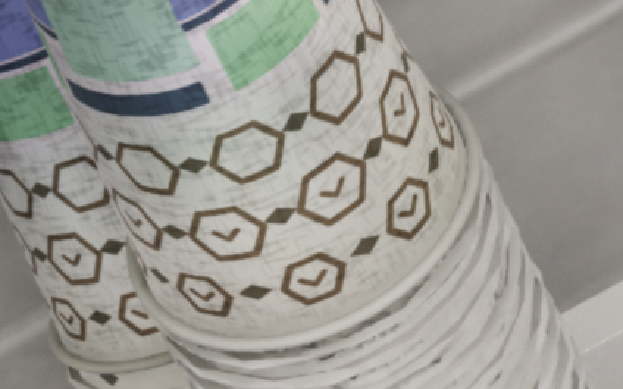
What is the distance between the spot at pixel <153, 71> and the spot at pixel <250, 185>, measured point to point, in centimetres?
3.7 centimeters
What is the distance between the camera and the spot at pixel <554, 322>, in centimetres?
74.7 centimeters
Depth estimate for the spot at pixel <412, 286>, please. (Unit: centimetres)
68.3 centimeters
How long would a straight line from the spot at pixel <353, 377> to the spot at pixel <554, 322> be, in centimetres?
6.9 centimeters
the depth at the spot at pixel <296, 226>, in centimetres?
66.7 centimeters
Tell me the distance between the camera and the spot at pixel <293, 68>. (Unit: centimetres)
64.7 centimeters
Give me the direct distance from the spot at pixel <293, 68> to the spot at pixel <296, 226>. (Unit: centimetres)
4.0 centimeters
